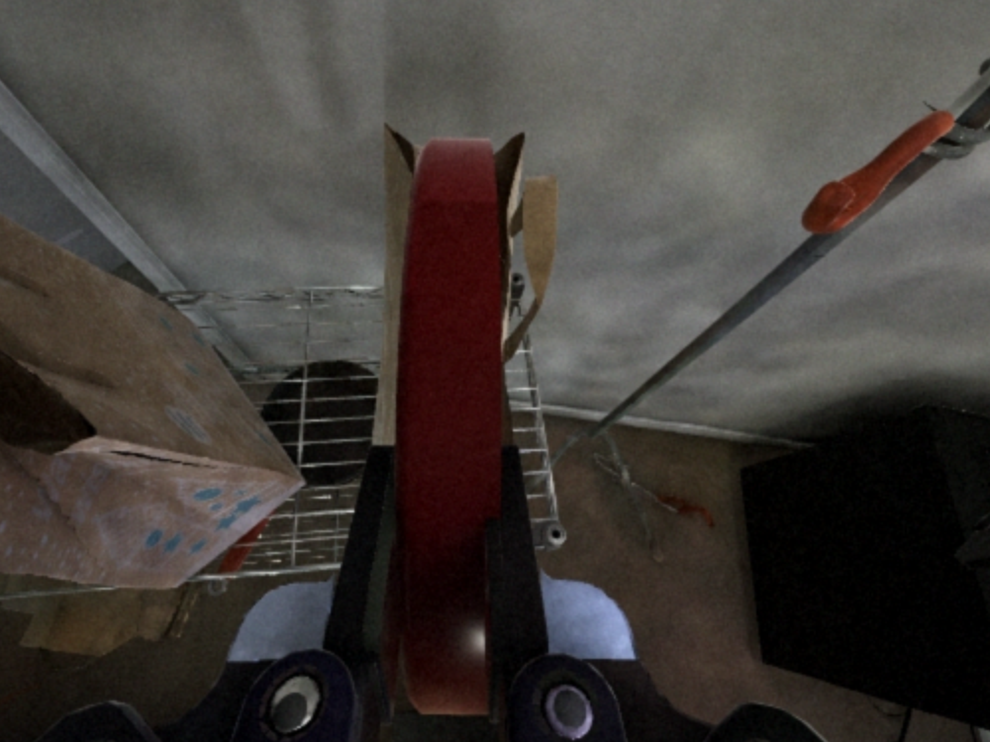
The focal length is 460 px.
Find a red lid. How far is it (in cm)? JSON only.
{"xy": [462, 452], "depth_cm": 7.1}
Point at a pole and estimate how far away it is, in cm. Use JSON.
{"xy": [899, 167], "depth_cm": 27.3}
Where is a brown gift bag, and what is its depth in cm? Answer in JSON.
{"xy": [107, 503], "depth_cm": 37.4}
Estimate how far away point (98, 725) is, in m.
0.047
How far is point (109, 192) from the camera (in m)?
0.842
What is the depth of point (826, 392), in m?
1.261
